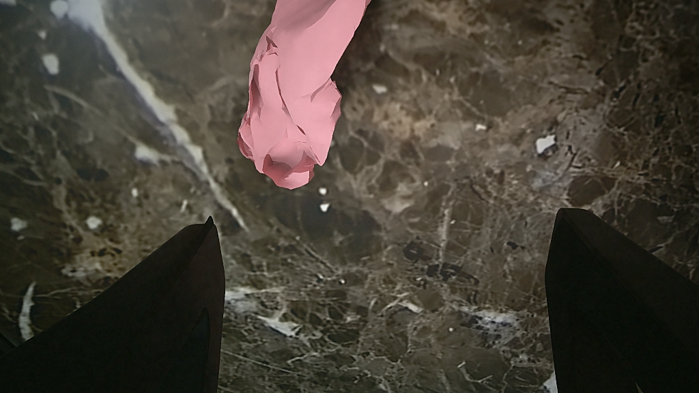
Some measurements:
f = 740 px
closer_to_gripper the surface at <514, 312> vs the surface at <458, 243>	The surface at <458, 243>.
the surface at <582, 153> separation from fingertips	15.4 centimetres.
